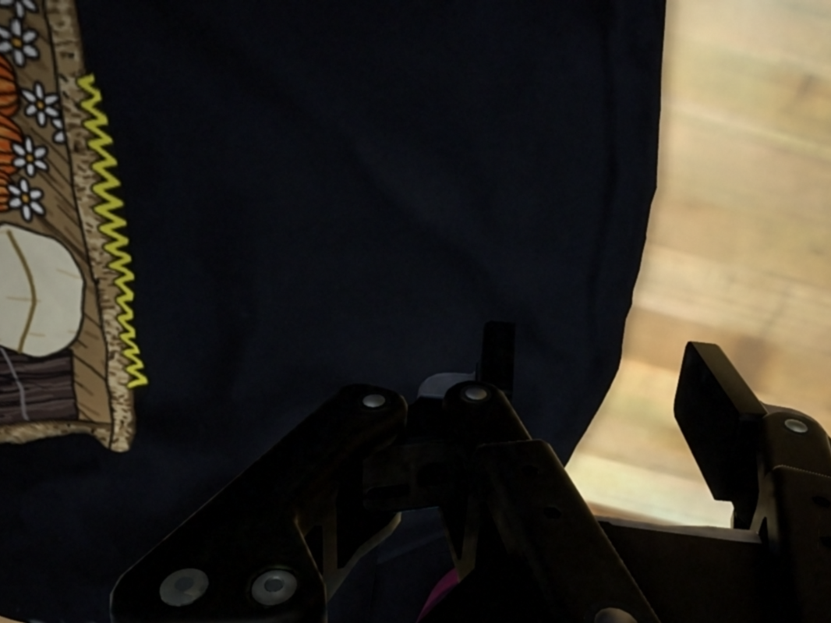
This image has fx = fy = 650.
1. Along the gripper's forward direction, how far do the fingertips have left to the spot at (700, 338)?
11.2 cm
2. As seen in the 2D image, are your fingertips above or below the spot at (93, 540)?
above
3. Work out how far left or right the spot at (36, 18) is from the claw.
left 19.9 cm
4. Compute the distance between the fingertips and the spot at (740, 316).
14.1 cm
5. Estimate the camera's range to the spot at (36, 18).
24.3 cm
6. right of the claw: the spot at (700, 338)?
yes
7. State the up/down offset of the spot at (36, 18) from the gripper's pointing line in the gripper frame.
up 8.5 cm
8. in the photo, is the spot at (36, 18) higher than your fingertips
yes
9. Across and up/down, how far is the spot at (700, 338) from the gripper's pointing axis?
right 6.3 cm; down 4.3 cm
